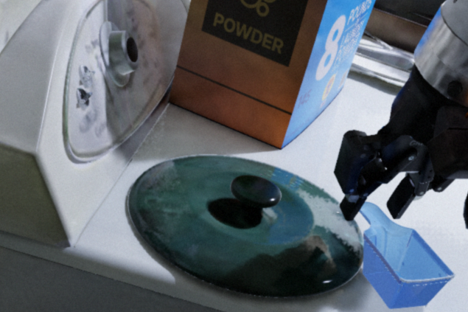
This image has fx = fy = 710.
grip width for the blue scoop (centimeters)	8.8
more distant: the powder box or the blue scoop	powder box
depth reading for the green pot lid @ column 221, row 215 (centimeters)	70.7
